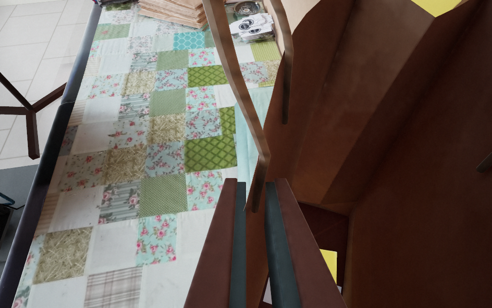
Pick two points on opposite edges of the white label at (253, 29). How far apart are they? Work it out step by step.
True size ≈ 9.4 cm
Endpoints: (239, 33), (270, 26)
Apparent size = √((270 − 239)² + (33 − 26)²) = 32 px
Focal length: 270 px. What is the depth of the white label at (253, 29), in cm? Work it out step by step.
Depth = focal length × true size ÷ apparent size = 270 × 9.4 ÷ 32 = 79.3 cm
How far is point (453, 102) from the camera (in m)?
0.171
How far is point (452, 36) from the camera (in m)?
0.165
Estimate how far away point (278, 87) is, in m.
0.123
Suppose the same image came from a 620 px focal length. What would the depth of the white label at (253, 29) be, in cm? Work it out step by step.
Depth = focal length × true size ÷ apparent size = 620 × 9.4 ÷ 32 = 182.1 cm
